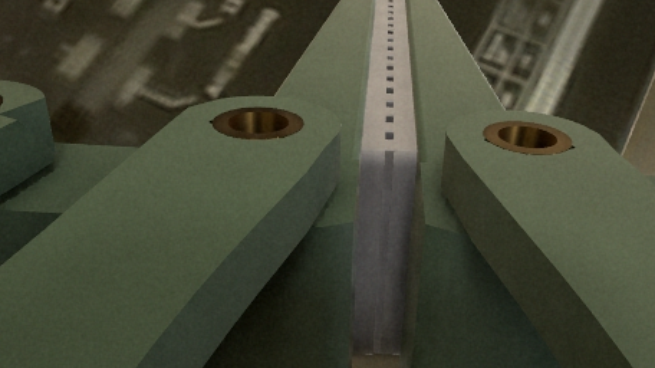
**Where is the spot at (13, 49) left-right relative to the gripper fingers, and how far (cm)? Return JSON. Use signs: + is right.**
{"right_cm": -7.8}

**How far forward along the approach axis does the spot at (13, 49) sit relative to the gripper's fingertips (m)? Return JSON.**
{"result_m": 0.028}

